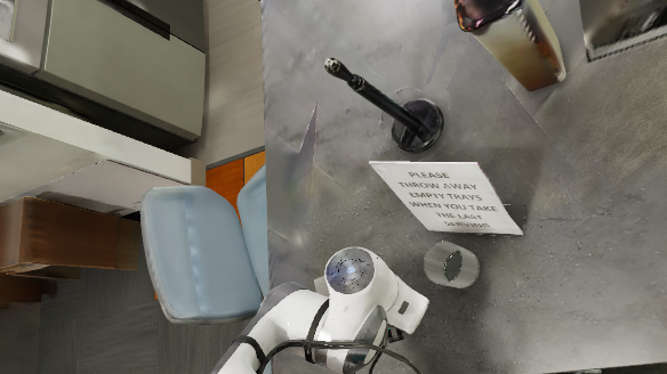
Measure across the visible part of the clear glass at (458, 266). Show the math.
True size ≈ 11.3 cm
Opposite edges: (423, 258), (479, 272)
Size in the image = √((479 - 423)² + (272 - 258)²) = 58 px
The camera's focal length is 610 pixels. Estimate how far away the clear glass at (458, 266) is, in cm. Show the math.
Depth = focal length · true size / size in the image = 610 · 11.3 / 58 = 118.8 cm
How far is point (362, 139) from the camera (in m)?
1.376
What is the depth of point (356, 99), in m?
1.403
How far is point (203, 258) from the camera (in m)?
1.863
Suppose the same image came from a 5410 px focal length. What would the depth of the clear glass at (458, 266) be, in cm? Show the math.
Depth = focal length · true size / size in the image = 5410 · 11.3 / 58 = 1054.0 cm
